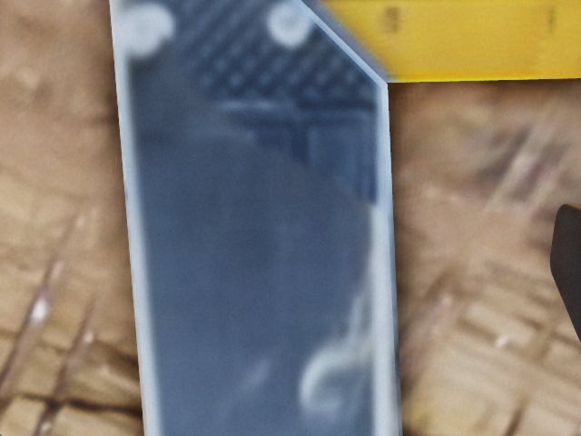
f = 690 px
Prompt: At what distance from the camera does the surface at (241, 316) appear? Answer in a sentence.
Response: The surface at (241, 316) lies at roughly 4.5 inches from the camera.

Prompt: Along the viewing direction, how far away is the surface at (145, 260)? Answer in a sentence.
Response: The surface at (145, 260) has a depth from the camera of 4.4 inches.

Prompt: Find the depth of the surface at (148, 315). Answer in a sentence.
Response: The surface at (148, 315) is at a depth of 4.5 inches.

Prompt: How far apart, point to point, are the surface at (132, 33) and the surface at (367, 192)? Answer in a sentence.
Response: Measured in 3D, the distance from the surface at (132, 33) to the surface at (367, 192) is 1.7 inches.

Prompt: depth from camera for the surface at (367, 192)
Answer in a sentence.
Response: Measured from the camera, the surface at (367, 192) is 4.4 inches away.

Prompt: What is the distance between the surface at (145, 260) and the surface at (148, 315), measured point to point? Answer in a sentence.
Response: Taking depth into account, the surface at (145, 260) and the surface at (148, 315) are 0.4 inches apart.

